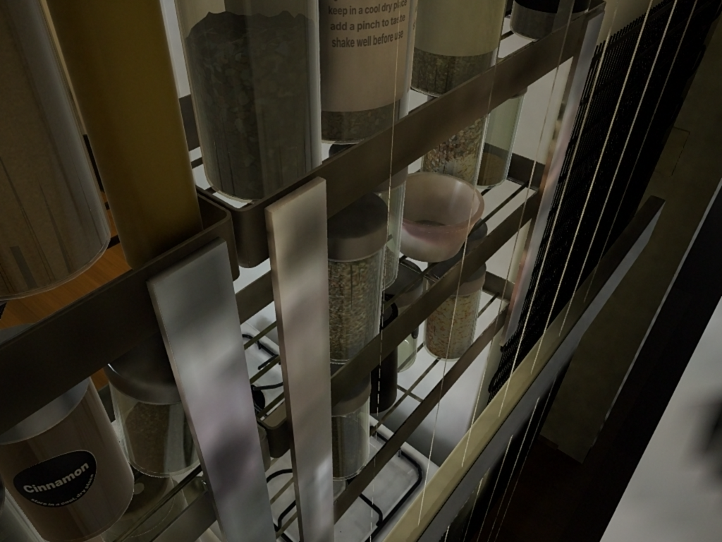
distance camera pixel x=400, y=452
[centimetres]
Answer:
94.7 centimetres
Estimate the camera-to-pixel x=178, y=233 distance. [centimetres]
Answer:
17.7 centimetres
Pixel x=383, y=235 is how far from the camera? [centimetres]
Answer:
27.1 centimetres
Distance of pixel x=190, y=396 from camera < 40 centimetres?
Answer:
Yes
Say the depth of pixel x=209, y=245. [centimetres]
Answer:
17.7 centimetres
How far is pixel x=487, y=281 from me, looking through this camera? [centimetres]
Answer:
55.5 centimetres
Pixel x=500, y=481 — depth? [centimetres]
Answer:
165.3 centimetres
